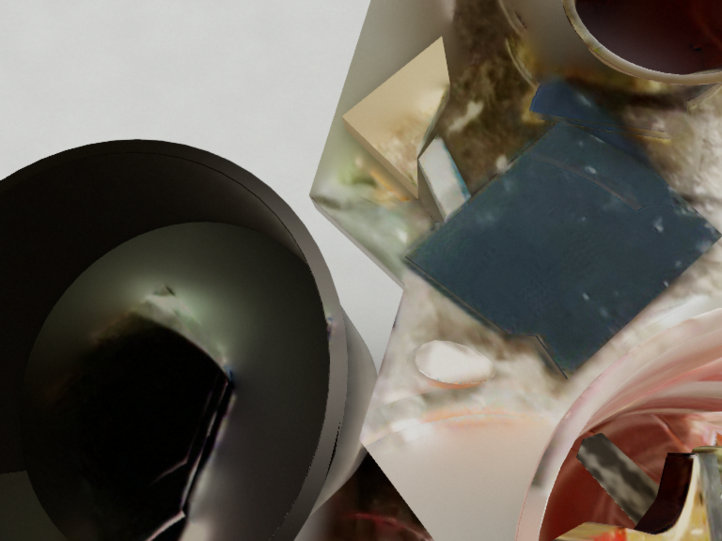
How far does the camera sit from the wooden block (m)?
About 0.423 metres.
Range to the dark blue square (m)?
About 0.398 metres.
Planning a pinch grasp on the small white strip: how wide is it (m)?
About 0.026 metres.
